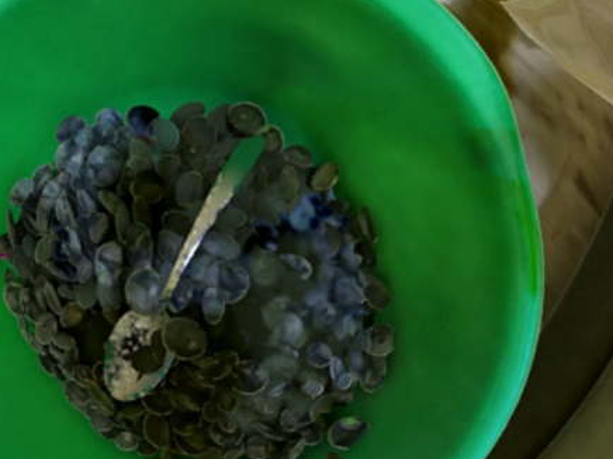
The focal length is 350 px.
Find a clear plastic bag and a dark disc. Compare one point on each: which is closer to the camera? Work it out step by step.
Clear plastic bag: pixel (575, 25), depth ≈ 7.2 cm
Dark disc: pixel (243, 372), depth ≈ 19.4 cm
Depths: 7.2 < 19.4
Closer: clear plastic bag
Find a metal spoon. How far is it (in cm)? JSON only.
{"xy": [118, 385], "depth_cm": 17.0}
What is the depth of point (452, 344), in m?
0.150
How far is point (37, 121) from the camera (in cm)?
18.5
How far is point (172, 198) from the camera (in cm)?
19.9
